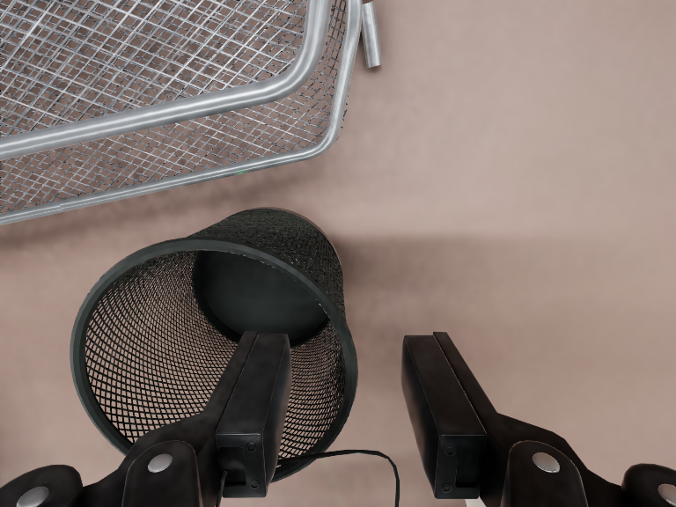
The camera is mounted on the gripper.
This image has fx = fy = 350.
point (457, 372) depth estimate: 0.099 meters
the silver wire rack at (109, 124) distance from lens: 0.081 meters
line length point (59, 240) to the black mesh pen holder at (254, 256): 0.166 meters
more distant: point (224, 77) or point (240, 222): Point (224, 77)
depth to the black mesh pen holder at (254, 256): 0.098 meters
